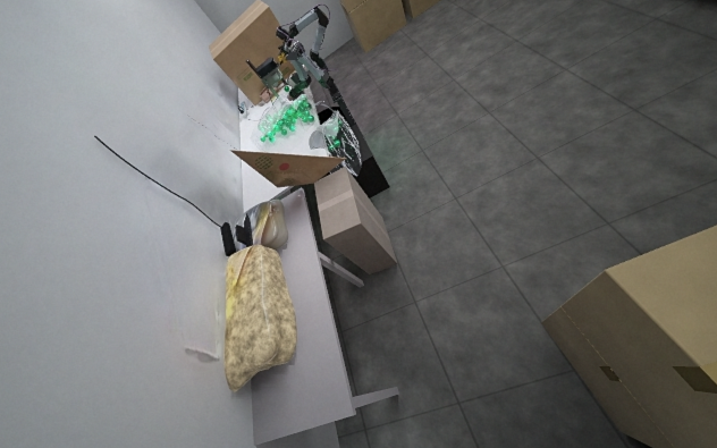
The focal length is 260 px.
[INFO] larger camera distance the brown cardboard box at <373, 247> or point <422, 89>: Point <422, 89>.
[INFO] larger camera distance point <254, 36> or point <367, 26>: Point <367, 26>.
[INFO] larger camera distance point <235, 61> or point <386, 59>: Point <386, 59>.
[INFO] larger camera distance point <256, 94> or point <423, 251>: Point <256, 94>.
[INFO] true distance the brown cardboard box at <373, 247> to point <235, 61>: 2.03 metres.
